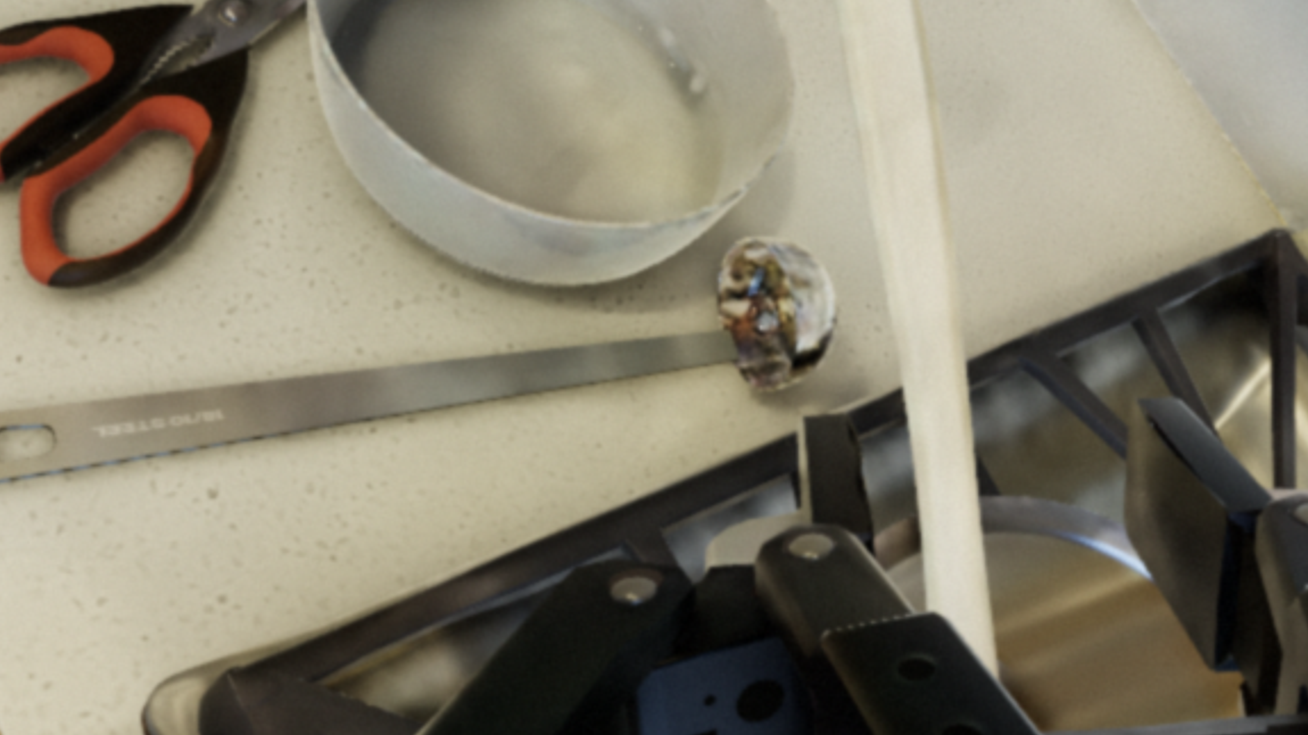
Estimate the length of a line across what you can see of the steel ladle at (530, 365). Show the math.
Physical size ≈ 25.3 cm
Opposite edges: (49, 475), (834, 297)
Size in pixels = sqrt((834 - 49)^2 + (475 - 297)^2) = 805 px
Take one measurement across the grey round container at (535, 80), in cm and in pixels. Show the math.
Physical size ≈ 17.6 cm
Opposite edges: (316, 75), (793, 75)
Size in pixels = 793 - 316 = 477 px
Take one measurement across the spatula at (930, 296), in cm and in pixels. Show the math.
Physical size ≈ 1.7 cm
Opposite edges: (887, 304), (959, 292)
Size in pixels = sqrt((959 - 887)^2 + (304 - 292)^2) = 73 px
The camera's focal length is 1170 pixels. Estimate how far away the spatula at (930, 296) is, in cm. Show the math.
Distance = focal length * physical size / size in pixels = 1170 * 1.7 / 73 = 27.2 cm
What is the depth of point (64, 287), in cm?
36.5
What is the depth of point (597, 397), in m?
0.435
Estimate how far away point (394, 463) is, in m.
0.392
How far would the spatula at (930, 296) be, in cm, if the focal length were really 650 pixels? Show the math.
Distance = focal length * physical size / size in pixels = 650 * 1.7 / 73 = 15.1 cm
